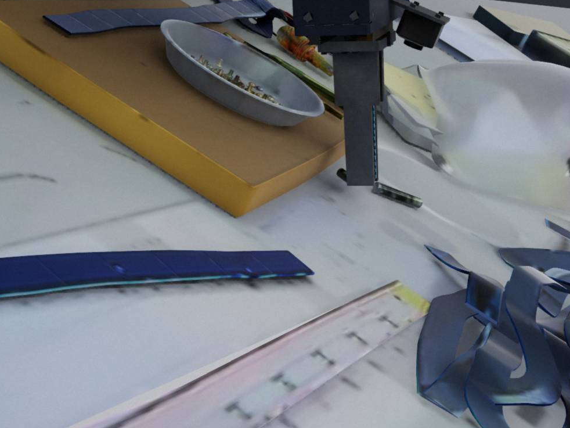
Comparing how far the translucent white plastic bag at (x=516, y=128) and the dark blue strap at (x=26, y=275) are from the camera, the nearer is the dark blue strap.
Comparing how far pixel (x=233, y=169) and the measuring strip at (x=255, y=377) are from the camera, the nearer is the measuring strip at (x=255, y=377).
Comparing how far pixel (x=251, y=370) and pixel (x=449, y=24) are from the camera, the nearer is pixel (x=251, y=370).
Comparing how far pixel (x=251, y=313) and pixel (x=410, y=276) are from the camera, the nearer is pixel (x=251, y=313).
The dark blue strap at (x=26, y=275) and the measuring strip at (x=255, y=377) are 10.0 cm apart.
